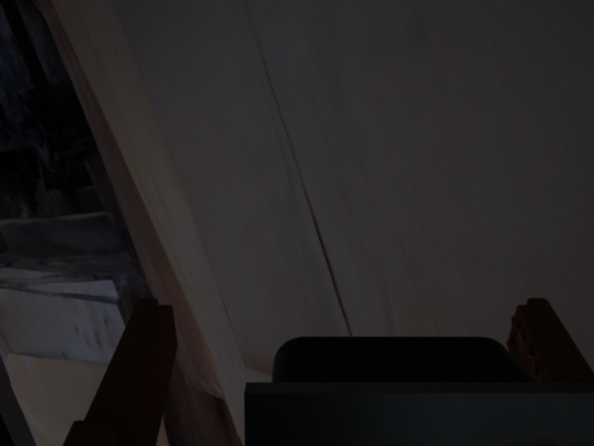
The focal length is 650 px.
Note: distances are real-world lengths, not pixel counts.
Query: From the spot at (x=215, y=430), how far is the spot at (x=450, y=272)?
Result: From the spot at (x=215, y=430) to the spot at (x=450, y=272) it is 996mm.
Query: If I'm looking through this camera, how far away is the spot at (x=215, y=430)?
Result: The spot at (x=215, y=430) has a depth from the camera of 1200mm.
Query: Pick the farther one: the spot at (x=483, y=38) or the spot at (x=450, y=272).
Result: Seen from the camera, of the spot at (x=483, y=38) and the spot at (x=450, y=272) the further one is the spot at (x=450, y=272).
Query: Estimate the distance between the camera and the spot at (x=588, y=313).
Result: The image puts the spot at (x=588, y=313) at a depth of 245mm.
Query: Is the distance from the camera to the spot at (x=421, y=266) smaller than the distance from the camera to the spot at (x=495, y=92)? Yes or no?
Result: no
